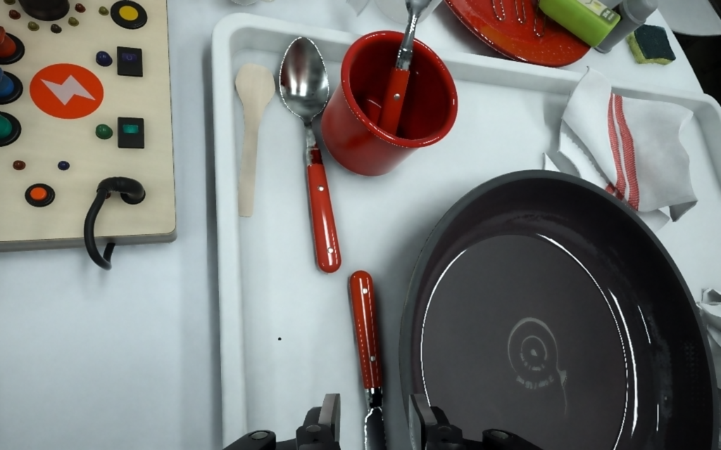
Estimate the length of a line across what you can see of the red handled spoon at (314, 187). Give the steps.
True span ~ 19.3 cm
Endpoints: (298, 38), (324, 271)
Span in pixels = sqrt((324 - 298)**2 + (271 - 38)**2) = 234 px
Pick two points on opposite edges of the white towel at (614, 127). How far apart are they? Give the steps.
True span ~ 14.8 cm
Endpoints: (569, 93), (692, 186)
Span in pixels = sqrt((692 - 569)**2 + (186 - 93)**2) = 154 px
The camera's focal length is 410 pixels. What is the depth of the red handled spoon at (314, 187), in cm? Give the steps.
Depth = focal length * true span / span in pixels = 410 * 19.3 / 234 = 33.8 cm
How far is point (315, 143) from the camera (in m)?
0.339
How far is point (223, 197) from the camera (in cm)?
28.2
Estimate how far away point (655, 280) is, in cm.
39.7
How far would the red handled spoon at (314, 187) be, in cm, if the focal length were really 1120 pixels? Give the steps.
Depth = focal length * true span / span in pixels = 1120 * 19.3 / 234 = 92.4 cm
